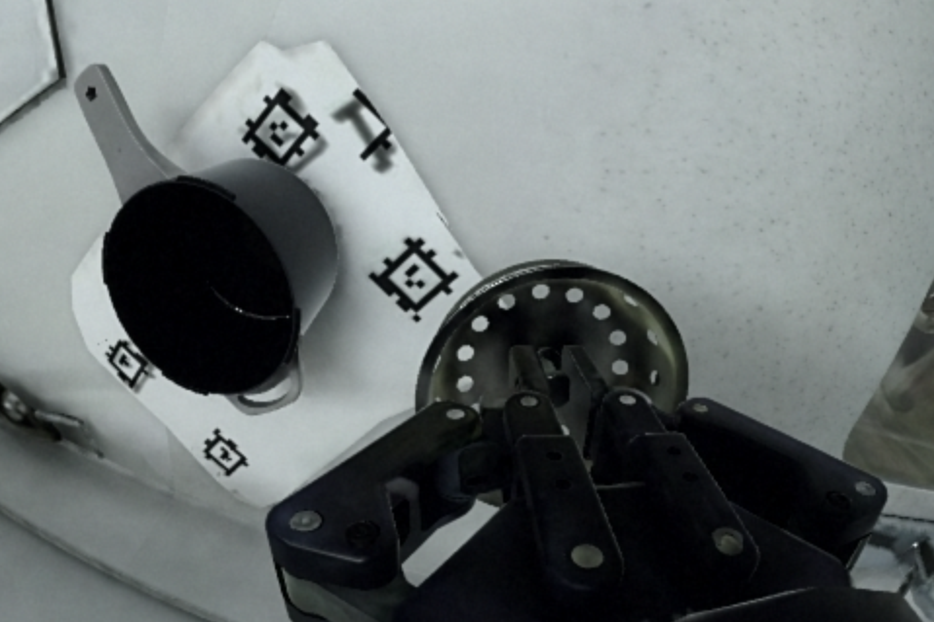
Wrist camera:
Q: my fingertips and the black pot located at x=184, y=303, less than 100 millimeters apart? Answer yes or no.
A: no
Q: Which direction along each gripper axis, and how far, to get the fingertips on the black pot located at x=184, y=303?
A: left 192 millimeters, down 17 millimeters, forward 125 millimeters
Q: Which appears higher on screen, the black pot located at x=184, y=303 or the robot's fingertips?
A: the black pot located at x=184, y=303
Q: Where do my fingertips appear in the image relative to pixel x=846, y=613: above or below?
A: above
